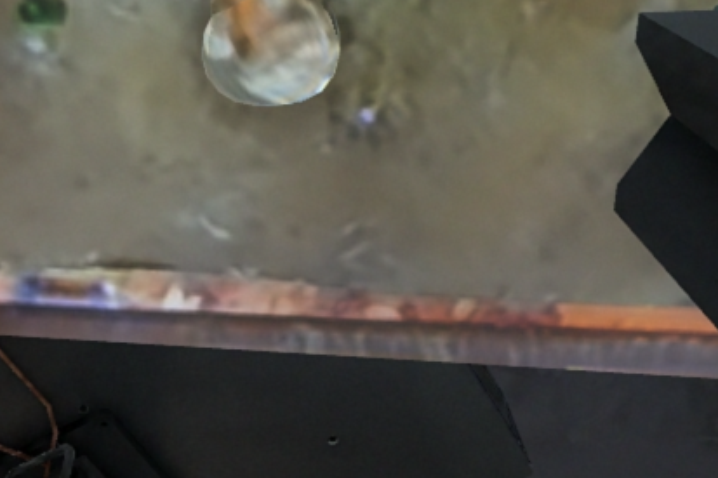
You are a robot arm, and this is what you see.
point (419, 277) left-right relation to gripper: Right.
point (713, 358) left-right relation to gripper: Right.
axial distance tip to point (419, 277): 1.8 cm.
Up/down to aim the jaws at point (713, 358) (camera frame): Down.
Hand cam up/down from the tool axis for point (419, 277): Down.
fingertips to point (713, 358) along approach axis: 1.8 cm.
